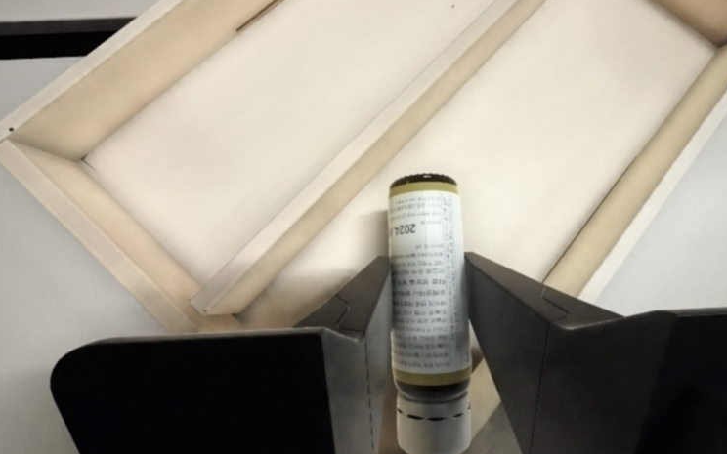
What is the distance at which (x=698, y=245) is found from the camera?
12.6 centimetres

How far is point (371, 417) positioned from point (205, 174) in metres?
0.114

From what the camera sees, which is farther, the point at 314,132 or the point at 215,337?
the point at 314,132

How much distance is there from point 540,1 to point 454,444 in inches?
7.24

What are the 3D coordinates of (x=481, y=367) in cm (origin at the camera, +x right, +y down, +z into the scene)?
(4.5, 5.2, 11.9)

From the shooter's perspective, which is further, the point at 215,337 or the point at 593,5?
the point at 593,5

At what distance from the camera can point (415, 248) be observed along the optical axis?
9.4cm

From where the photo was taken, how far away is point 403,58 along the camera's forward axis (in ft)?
0.474

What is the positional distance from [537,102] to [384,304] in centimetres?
12.1

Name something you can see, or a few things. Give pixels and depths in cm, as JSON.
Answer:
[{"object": "white bottle", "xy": [420, 301], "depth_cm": 9.1}]

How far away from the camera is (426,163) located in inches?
5.36

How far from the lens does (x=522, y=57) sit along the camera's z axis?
0.142 m

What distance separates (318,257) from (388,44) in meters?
0.101

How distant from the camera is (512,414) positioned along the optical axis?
7.3 cm

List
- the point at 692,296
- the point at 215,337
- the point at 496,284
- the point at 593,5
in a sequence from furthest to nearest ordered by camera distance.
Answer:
the point at 593,5 → the point at 692,296 → the point at 496,284 → the point at 215,337

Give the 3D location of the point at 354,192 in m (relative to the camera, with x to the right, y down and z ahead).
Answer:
(-0.002, -0.014, 0.130)

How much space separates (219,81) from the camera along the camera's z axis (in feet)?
0.480

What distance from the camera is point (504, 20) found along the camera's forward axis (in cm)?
12.4
